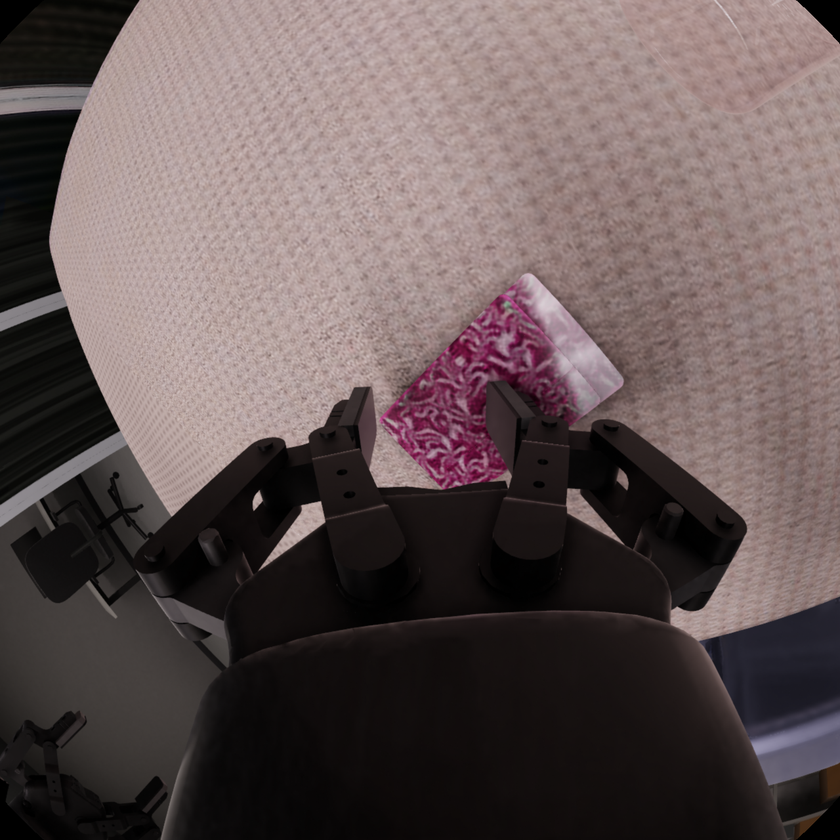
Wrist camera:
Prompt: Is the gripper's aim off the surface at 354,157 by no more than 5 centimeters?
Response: No

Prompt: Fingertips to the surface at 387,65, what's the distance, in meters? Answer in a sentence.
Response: The surface at 387,65 is located 0.151 meters from the end effector's fingertips.

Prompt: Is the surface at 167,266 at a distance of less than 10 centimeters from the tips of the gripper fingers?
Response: No

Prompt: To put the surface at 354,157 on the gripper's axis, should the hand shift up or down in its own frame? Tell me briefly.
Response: Move the gripper up.

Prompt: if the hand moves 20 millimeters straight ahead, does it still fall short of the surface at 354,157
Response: Yes

